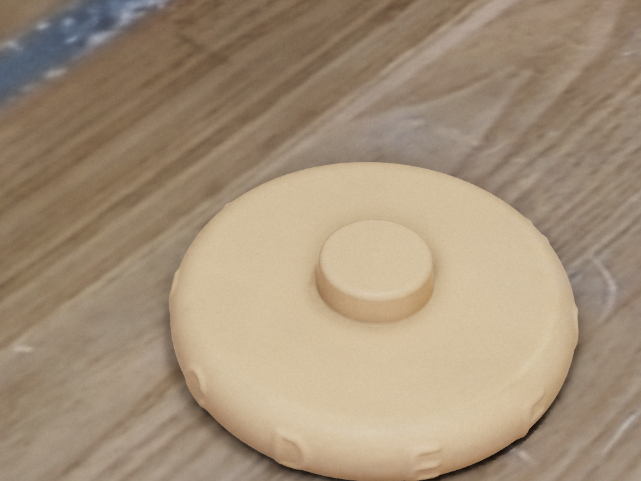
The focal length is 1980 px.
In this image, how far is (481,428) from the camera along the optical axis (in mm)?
427

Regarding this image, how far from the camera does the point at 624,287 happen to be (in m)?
0.48

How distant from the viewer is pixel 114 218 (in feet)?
1.61

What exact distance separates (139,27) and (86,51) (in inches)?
0.70

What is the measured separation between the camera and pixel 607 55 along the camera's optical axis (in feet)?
1.78

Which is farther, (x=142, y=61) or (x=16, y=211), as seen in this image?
(x=142, y=61)

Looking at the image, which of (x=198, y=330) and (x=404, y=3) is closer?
(x=198, y=330)

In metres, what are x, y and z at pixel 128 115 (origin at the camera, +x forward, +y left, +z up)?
(0.520, 0.050, 0.033)

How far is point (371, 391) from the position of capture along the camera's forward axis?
429mm

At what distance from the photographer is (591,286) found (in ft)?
1.57

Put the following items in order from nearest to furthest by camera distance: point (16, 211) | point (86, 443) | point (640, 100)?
1. point (86, 443)
2. point (16, 211)
3. point (640, 100)

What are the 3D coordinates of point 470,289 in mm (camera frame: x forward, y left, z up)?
(451, -34, -11)

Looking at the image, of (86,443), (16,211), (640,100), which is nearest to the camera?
(86,443)

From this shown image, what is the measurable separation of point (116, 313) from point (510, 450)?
0.324 feet

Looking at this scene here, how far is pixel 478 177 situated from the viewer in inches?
19.92

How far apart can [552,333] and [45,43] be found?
17.7 centimetres

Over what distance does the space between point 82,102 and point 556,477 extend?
0.556 feet

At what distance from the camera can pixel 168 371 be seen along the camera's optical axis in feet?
1.49

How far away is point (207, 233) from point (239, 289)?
2.1cm

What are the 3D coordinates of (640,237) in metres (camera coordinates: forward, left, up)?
(0.491, -0.079, 0.001)

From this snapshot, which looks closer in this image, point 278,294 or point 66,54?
point 278,294

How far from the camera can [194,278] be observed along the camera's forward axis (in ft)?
1.49
